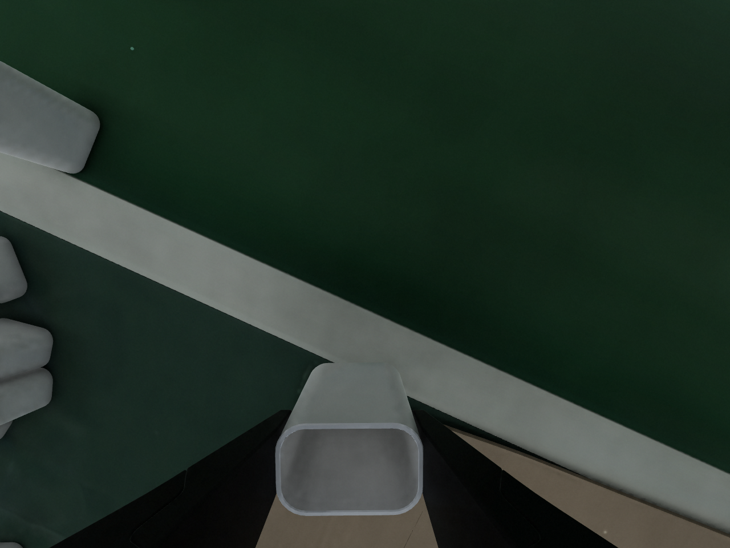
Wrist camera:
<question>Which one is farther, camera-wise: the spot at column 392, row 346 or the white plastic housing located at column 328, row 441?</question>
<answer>The spot at column 392, row 346</answer>
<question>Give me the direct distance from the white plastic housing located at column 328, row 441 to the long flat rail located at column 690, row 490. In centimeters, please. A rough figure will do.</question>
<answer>24 cm</answer>
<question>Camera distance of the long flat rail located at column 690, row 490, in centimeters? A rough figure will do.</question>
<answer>15 cm</answer>
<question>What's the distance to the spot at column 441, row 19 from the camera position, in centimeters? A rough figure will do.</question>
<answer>14 cm</answer>
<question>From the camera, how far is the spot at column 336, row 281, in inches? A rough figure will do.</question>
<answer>6 in</answer>
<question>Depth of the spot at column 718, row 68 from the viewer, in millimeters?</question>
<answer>140 mm</answer>
